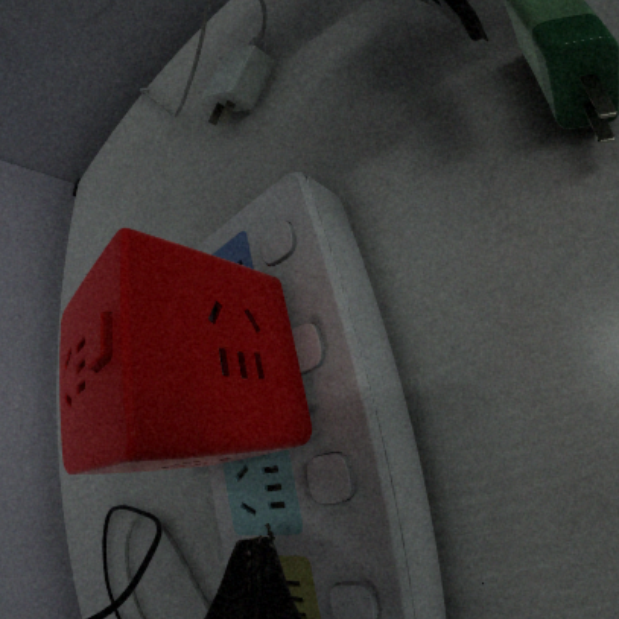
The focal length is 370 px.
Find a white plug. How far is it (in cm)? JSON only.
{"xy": [244, 79], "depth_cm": 19.0}
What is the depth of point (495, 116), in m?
0.103
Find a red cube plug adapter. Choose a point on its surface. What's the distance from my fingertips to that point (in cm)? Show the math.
Where the fingertips would meet: pixel (252, 550), depth ≈ 9.2 cm
Red cube plug adapter: pixel (154, 307), depth ≈ 8.4 cm
Forward = object depth - fingertip depth = 8.4 - 9.2 = -0.8 cm
Right of the fingertips ≈ -2.3 cm
Down from the fingertips ≈ -6.7 cm
Straight-line distance = √(forward² + right² + down²) = √((-0.8)² + (-2.3)² + (-6.7)²) = 7.1 cm
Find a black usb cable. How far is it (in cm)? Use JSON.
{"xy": [133, 586], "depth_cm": 14.2}
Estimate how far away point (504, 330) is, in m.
0.099
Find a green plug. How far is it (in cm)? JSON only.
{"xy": [568, 53], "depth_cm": 5.3}
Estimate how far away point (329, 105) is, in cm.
16.2
